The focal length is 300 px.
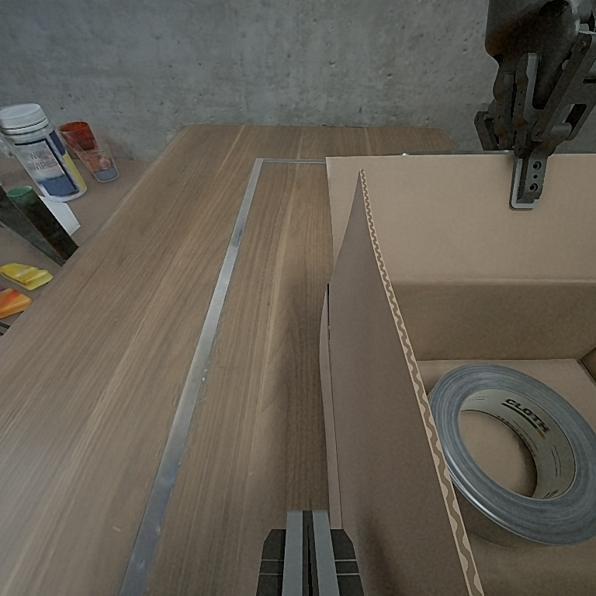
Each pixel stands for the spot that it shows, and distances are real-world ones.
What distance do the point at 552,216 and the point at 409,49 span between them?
2.336ft

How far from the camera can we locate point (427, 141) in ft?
2.569

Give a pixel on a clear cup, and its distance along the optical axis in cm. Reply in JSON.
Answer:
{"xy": [103, 159], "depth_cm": 85.2}

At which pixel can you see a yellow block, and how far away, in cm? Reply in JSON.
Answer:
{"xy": [35, 277], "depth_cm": 59.6}

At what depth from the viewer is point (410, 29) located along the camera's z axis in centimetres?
69.9

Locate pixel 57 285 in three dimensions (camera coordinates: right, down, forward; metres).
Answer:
(-0.358, -0.019, 0.450)

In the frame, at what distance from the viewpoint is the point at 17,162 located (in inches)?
38.71

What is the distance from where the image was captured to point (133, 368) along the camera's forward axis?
35.8 centimetres

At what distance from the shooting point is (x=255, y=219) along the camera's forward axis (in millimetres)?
559

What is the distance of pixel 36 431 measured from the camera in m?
0.311

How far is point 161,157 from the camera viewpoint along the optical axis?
73.4 cm

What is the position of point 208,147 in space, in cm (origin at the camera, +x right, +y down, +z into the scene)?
(-22.8, -38.2, 76.8)

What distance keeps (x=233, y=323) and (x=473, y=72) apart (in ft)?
2.821

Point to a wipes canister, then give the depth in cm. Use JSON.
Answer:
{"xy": [47, 174], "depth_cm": 76.8}

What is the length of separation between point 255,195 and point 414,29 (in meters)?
0.551

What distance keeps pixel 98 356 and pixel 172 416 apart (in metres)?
0.133

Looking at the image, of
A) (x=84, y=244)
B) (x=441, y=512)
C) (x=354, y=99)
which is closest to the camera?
(x=441, y=512)

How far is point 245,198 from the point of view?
607 millimetres

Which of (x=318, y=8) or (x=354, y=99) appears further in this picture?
(x=354, y=99)

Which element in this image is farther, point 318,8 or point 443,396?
point 318,8
